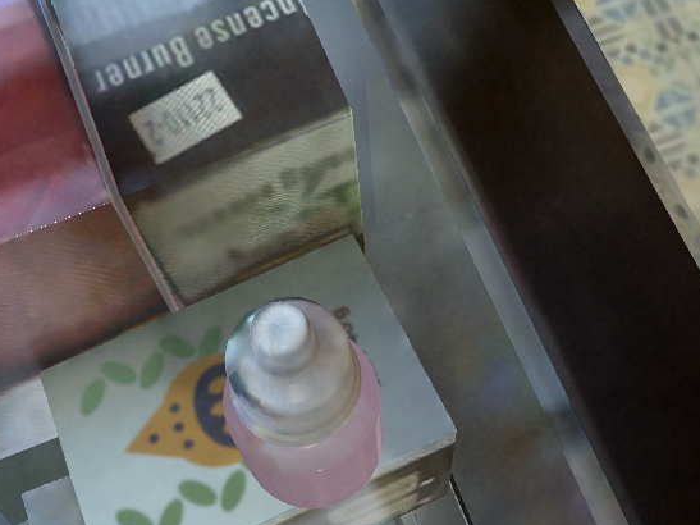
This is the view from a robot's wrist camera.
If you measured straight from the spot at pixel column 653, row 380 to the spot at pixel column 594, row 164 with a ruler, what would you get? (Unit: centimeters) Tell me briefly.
Best guess: 4.9 centimeters.
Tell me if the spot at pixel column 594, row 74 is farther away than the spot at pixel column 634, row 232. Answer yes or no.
Yes.
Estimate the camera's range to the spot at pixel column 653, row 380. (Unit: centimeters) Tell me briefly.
I'd estimate 22.4 centimeters.
